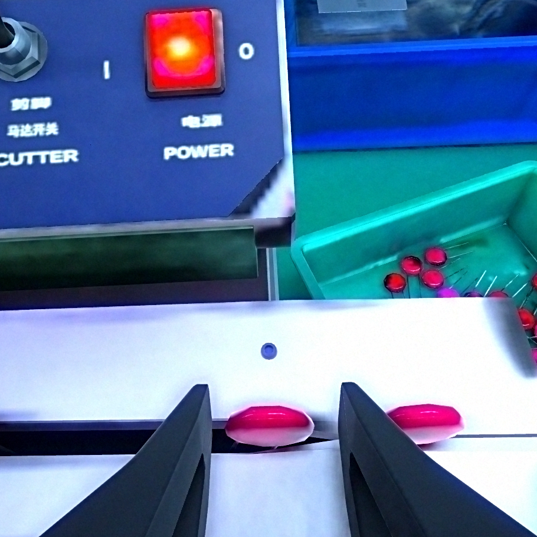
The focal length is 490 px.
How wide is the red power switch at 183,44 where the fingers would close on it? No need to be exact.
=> roughly 2 centimetres
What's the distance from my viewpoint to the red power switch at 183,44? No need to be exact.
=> roughly 14 centimetres
